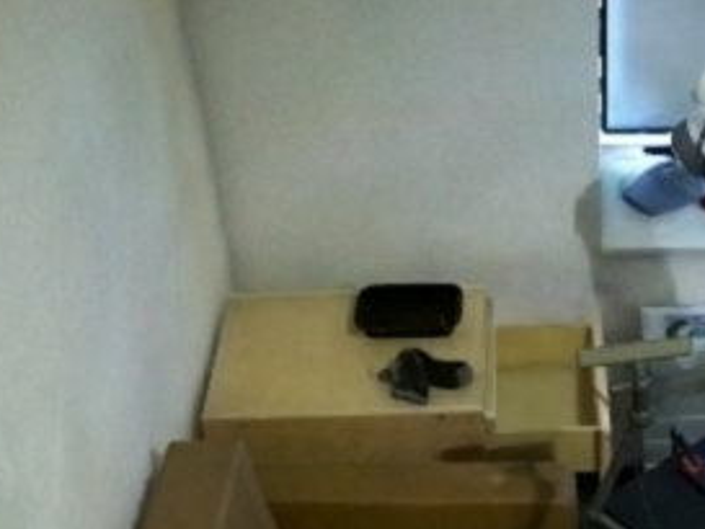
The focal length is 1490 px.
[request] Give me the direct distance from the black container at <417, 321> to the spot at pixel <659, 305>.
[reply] 0.57m
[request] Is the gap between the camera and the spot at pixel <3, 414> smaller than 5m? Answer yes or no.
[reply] Yes
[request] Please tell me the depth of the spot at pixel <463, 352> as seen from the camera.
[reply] 3.03m
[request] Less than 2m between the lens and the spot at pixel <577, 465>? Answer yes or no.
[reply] No
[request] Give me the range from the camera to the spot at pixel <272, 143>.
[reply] 3.15m
